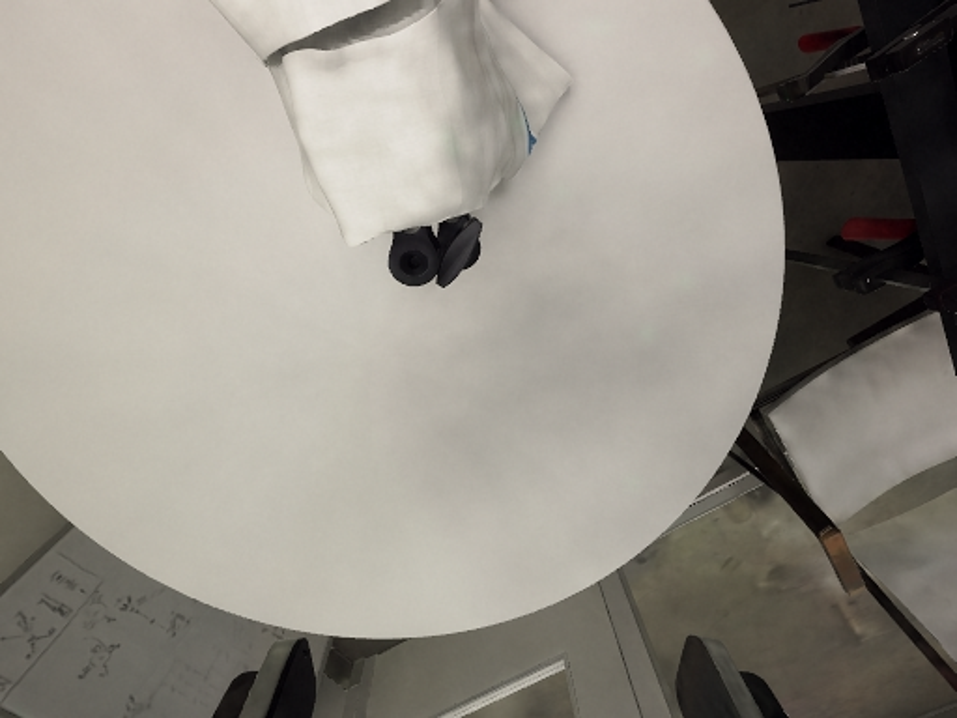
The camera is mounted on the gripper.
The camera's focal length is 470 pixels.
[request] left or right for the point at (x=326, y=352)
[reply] left
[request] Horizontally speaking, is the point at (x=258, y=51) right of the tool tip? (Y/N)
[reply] N
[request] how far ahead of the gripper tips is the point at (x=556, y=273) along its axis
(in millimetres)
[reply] approximately 395 millimetres
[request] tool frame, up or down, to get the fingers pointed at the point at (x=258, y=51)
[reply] up
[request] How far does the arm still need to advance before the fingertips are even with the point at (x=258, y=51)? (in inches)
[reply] approximately 5.3 inches
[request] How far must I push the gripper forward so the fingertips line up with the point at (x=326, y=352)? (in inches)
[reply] approximately 15.3 inches
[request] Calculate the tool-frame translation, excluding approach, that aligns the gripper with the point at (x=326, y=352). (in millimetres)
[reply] left by 169 millimetres, down by 81 millimetres
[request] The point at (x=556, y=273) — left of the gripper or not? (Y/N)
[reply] N
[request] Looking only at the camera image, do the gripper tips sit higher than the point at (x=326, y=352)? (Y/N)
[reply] N
